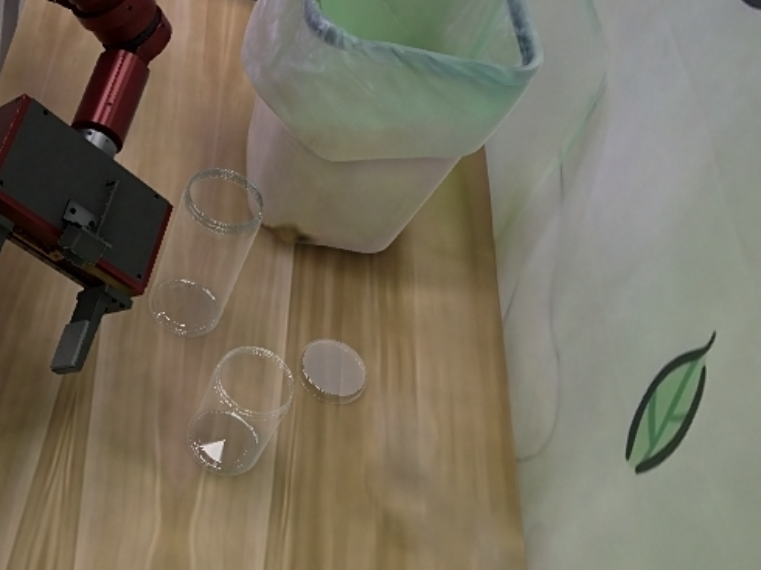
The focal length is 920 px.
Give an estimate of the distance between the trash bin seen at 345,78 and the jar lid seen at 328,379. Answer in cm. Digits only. 28.2
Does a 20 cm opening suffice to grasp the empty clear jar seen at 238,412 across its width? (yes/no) yes
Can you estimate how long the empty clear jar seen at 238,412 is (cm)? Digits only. 12.0
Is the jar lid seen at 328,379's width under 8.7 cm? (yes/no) yes
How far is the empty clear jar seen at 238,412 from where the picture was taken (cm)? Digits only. 72.5
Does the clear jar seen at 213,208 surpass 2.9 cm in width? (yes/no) yes
